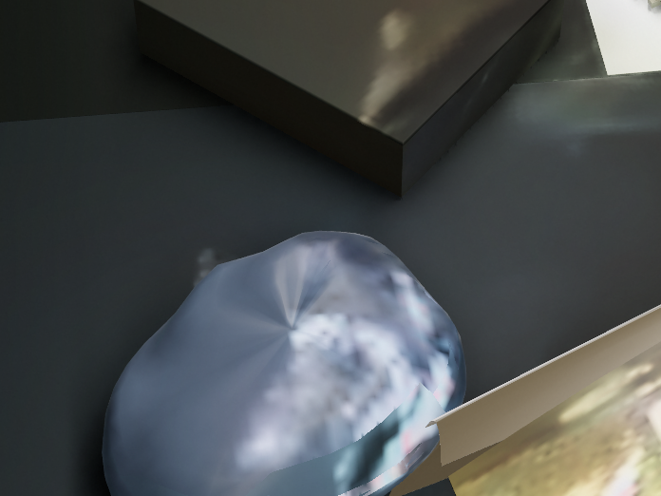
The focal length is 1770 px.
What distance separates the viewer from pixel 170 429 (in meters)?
0.55

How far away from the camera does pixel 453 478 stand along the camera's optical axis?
544mm

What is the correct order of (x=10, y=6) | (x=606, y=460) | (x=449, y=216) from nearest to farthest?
(x=606, y=460) < (x=449, y=216) < (x=10, y=6)

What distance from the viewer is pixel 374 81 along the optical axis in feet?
2.18

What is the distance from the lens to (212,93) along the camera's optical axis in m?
0.70

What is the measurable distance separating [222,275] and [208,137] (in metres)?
0.11

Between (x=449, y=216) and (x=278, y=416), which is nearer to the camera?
(x=278, y=416)

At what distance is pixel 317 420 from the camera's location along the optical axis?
553mm

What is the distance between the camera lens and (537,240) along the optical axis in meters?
0.65

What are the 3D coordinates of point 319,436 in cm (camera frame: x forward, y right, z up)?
(55.2, -0.3, -5.9)

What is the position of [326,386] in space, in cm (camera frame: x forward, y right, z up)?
(56.0, -0.1, -4.4)

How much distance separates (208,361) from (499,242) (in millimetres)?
137

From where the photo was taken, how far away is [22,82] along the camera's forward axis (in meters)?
0.71

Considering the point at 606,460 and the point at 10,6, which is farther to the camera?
the point at 10,6

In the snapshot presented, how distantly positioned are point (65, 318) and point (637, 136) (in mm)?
231

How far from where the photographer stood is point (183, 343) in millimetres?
574

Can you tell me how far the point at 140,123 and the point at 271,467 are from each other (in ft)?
0.64
